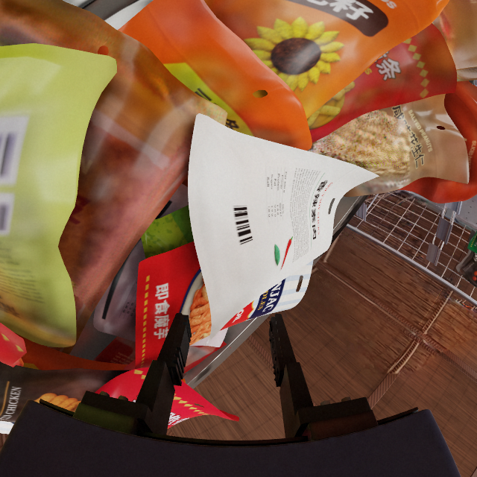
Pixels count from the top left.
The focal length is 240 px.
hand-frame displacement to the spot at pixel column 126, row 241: left by 6.3 centimeters, up by 4.1 centimeters, forward by 2.5 centimeters
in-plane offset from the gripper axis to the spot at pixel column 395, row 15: right by 10.7 centimeters, up by 19.6 centimeters
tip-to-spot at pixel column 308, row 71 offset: right by 5.4 centimeters, up by 15.0 centimeters, forward by 6.9 centimeters
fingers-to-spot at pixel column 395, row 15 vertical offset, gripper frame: up by 19.6 centimeters
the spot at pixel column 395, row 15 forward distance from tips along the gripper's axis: 3.3 centimeters
